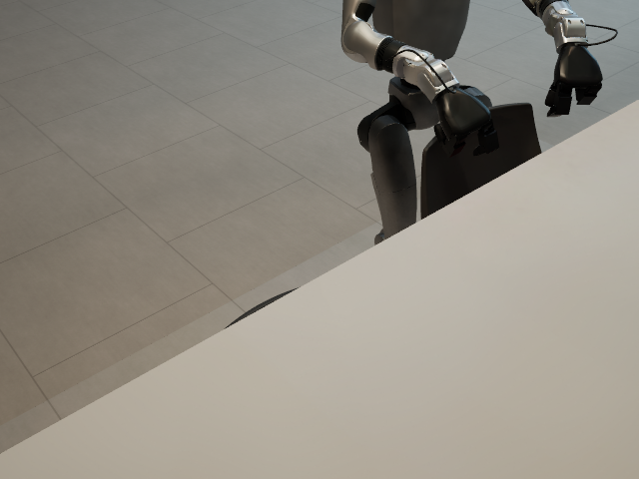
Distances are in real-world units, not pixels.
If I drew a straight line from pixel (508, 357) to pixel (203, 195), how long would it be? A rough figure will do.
Best guess: 2.1 metres.
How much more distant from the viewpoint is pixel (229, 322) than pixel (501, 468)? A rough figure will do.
1.5 metres more distance.
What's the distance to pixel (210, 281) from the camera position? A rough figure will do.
Approximately 2.4 metres.
